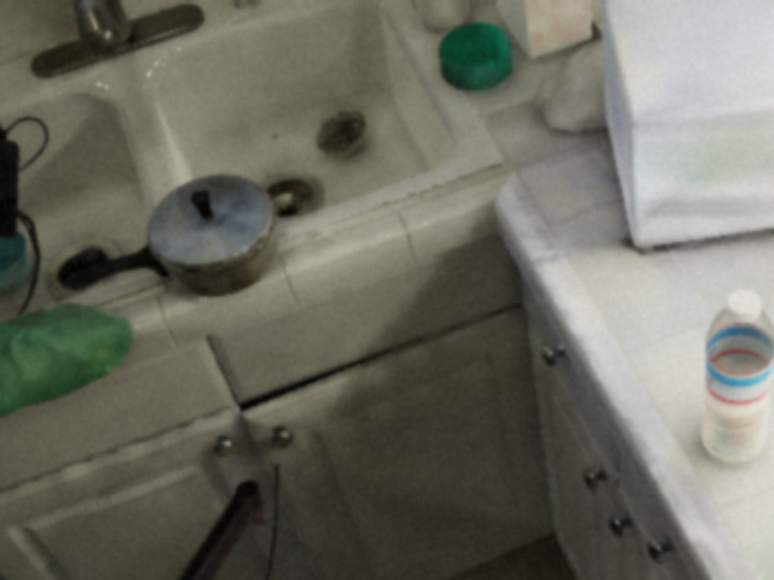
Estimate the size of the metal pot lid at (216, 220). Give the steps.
Real span ≈ 15.4 cm
Edges: (147, 238), (272, 207)
Apparent span = √((272 − 147)² + (238 − 207)²) = 129 px
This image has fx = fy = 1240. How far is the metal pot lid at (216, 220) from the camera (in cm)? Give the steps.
Depth = focal length × real span / apparent span = 1240 × 15.4 / 129 = 148.0 cm
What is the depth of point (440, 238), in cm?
154.3
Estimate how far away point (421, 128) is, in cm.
180.2
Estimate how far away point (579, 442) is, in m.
1.662
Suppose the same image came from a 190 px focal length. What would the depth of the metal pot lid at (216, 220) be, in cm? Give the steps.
Depth = focal length × real span / apparent span = 190 × 15.4 / 129 = 22.7 cm
